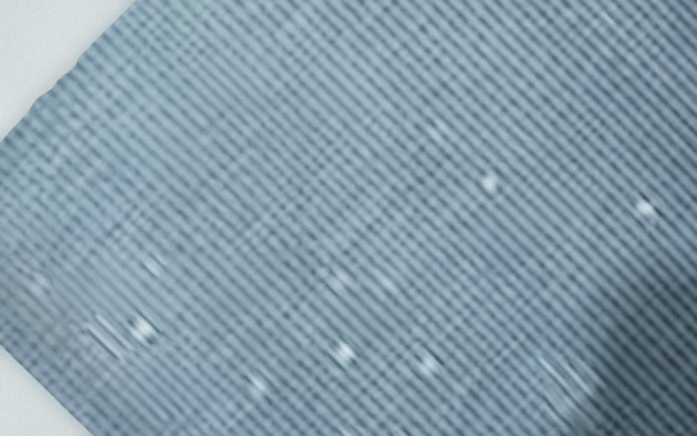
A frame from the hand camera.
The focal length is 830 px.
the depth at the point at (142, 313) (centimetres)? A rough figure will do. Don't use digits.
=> twenty centimetres
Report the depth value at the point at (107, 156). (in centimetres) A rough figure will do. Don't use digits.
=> nineteen centimetres
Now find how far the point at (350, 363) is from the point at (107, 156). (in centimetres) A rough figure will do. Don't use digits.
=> seven centimetres
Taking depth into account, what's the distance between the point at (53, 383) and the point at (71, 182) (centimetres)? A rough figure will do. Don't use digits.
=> five centimetres
